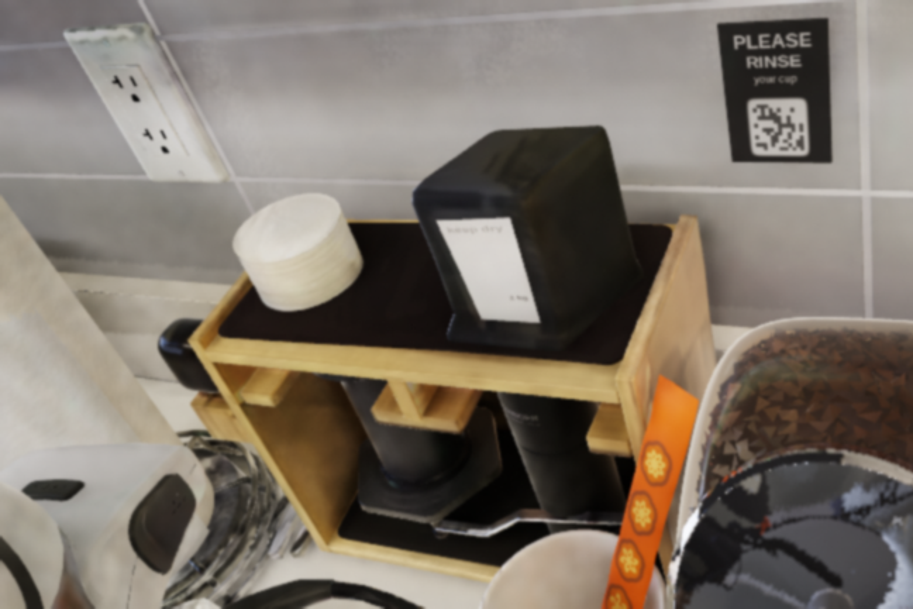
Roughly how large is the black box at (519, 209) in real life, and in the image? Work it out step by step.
Physical size ≈ 10.5 cm
Edges: (499, 129), (556, 350)
Size in pixels = √((556 − 499)² + (350 − 129)²) = 228 px
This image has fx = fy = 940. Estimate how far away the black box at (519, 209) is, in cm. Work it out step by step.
Distance from the camera = focal length × physical size / size in pixels = 940 × 10.5 / 228 = 43.3 cm
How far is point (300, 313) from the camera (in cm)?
50.8
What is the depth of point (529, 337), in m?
0.443
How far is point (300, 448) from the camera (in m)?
0.594
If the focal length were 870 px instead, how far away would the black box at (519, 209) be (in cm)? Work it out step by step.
Distance from the camera = focal length × physical size / size in pixels = 870 × 10.5 / 228 = 40.1 cm
